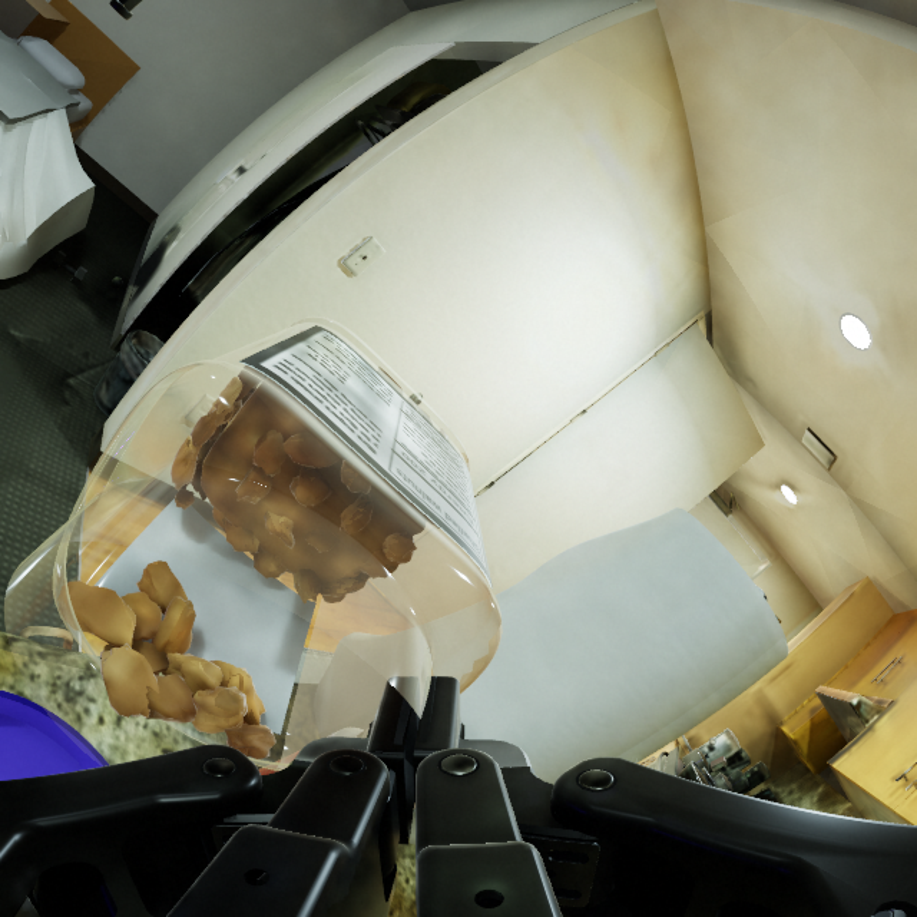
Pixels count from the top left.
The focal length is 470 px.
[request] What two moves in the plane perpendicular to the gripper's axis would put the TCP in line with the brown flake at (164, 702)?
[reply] left by 8.2 centimetres and down by 1.4 centimetres
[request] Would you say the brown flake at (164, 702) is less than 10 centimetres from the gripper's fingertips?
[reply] yes
